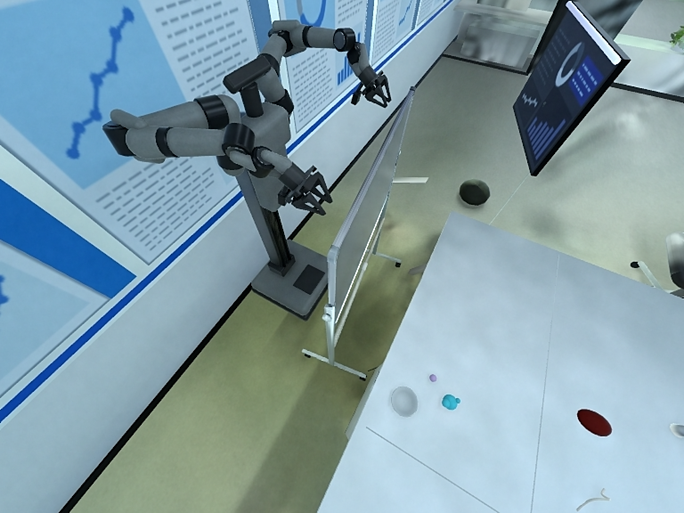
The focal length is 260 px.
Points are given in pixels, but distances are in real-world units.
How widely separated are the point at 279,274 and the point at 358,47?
1.368 m

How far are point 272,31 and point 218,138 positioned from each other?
0.735 metres

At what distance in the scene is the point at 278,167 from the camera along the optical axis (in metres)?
0.601

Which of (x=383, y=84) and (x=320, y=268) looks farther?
(x=320, y=268)

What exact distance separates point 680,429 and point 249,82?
1.869 meters

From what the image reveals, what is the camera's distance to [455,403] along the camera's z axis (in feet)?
3.054

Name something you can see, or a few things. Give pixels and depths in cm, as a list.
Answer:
- red mouse (598, 428): 90.7 cm
- bowl (400, 404): 95.8 cm
- whiteboard (340, 253): 66.8 cm

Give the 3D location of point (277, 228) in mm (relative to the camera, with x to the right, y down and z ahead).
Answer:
(-371, -161, 1469)

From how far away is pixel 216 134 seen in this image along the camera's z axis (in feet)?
1.822

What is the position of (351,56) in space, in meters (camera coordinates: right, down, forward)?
(0.034, -0.718, 0.918)

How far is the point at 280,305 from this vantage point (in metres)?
1.822

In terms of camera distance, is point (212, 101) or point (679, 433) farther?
point (679, 433)

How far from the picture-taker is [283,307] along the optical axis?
1.813 meters

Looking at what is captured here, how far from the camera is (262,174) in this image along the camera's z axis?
598mm

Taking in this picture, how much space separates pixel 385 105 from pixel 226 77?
1.821ft

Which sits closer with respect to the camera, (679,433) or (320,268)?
(679,433)

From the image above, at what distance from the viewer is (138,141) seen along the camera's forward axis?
0.556 metres

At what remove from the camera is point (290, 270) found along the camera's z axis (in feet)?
6.115
